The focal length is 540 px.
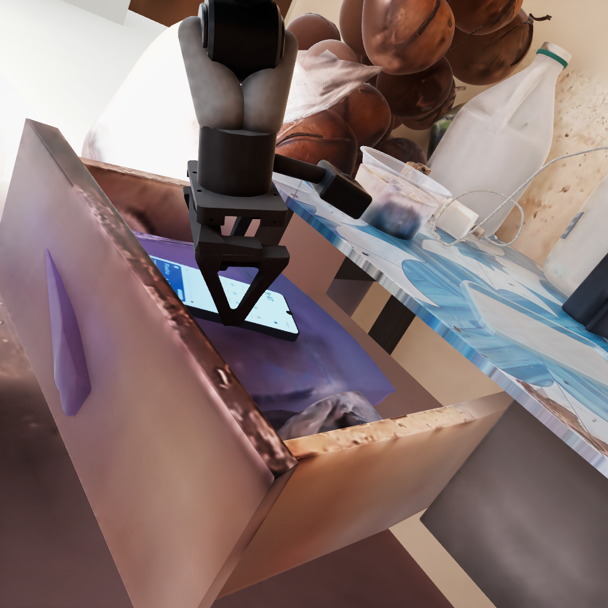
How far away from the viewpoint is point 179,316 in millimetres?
297

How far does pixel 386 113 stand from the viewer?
785 millimetres

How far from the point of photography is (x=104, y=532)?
334 millimetres

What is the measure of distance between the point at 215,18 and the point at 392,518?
1.272ft

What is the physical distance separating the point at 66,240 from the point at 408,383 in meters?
0.438

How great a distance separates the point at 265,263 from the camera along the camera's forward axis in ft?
1.269

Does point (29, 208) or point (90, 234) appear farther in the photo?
point (29, 208)

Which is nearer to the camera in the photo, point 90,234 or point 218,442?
point 218,442

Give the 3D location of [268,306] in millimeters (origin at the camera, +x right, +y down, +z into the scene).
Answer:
(-32, 2, 491)

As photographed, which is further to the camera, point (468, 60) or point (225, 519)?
point (468, 60)

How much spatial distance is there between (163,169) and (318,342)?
0.509 meters

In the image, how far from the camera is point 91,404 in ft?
1.147

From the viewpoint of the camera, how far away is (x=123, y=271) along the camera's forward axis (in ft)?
1.060

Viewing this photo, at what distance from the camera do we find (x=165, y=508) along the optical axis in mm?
284

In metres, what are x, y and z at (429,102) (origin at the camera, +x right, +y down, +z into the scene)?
(0.189, -0.303, 0.813)

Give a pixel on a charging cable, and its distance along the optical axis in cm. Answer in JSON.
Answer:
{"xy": [498, 208], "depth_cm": 61.5}

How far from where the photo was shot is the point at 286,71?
1.279 ft

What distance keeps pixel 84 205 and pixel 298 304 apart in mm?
239
